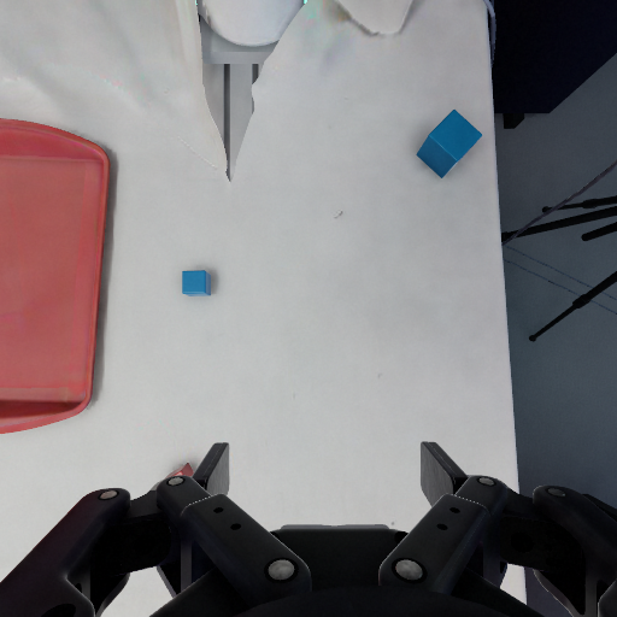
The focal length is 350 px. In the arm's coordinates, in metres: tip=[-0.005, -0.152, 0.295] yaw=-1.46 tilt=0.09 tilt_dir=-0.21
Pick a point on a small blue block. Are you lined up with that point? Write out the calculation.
Small blue block: pixel (199, 280)
Where the gripper would land: (307, 380)
Offset right in the picture ~ -0.136 m
Offset up in the picture ~ 0.127 m
Picture right, in the arm's axes = (cos(yaw), sin(yaw)) = (cos(-1.46), sin(-1.46)) = (0.111, -0.994)
Picture up, in the arm's axes = (-sin(yaw), cos(yaw)) = (0.994, 0.111)
Move = offset right * picture right + offset up * picture up = -0.136 * (0.111, -0.994) + 0.127 * (0.994, 0.111) = (0.111, 0.149) m
Target = tip + move = (-0.005, -0.152) + (0.111, 0.149) = (0.106, -0.003) m
Distance to move = sqrt(0.111**2 + 0.149**2) = 0.186 m
Lined up (within 0.02 m)? 0.186 >= 0.02, so no
